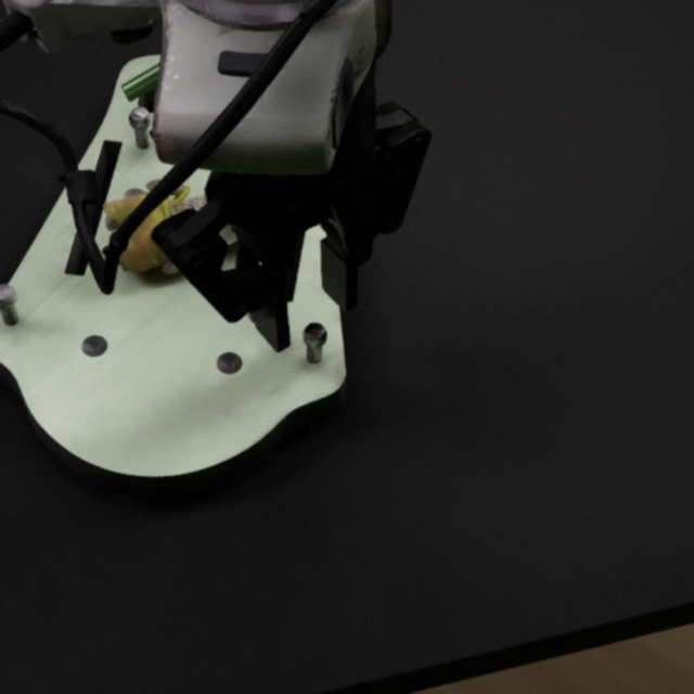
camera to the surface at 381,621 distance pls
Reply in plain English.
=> Estimated at 640 millimeters.
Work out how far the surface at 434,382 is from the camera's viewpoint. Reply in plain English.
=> 714 millimeters or so.
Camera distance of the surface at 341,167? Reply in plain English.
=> 556 millimeters.
